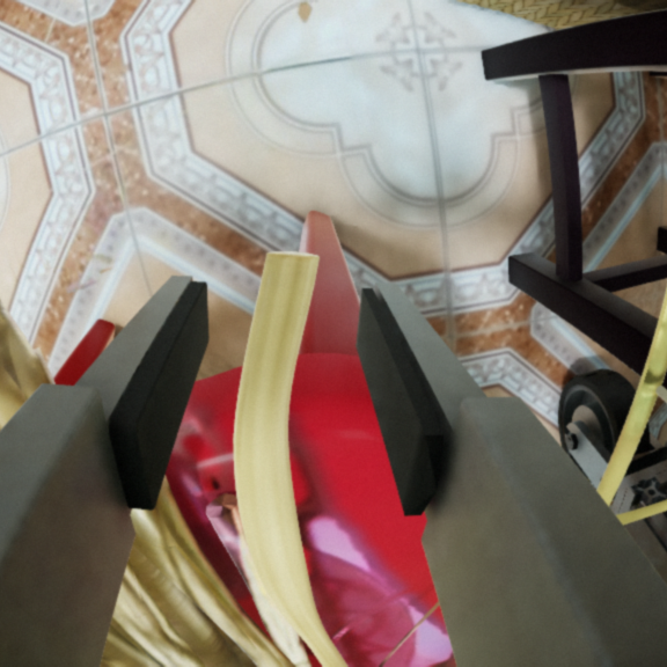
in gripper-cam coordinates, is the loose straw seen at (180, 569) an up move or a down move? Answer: Down
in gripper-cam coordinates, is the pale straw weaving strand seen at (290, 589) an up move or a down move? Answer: Down
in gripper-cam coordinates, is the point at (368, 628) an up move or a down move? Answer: Down
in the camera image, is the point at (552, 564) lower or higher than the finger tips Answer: Lower
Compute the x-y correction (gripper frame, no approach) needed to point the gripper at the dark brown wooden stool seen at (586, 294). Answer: Right 9.4in; down 3.0in
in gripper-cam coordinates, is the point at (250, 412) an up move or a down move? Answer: Down
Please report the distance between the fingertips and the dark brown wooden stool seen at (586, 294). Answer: About 13.1in
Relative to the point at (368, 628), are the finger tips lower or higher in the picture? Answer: Higher
